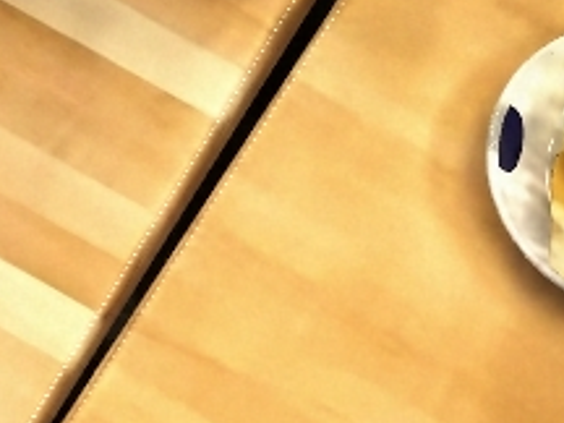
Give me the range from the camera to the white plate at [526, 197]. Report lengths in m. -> 1.82 m
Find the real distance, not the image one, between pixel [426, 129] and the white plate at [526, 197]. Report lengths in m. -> 0.05 m
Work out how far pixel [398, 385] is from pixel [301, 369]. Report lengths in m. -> 0.04 m
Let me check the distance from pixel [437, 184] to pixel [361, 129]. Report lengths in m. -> 0.04 m
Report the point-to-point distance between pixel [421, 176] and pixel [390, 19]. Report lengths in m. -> 0.07 m
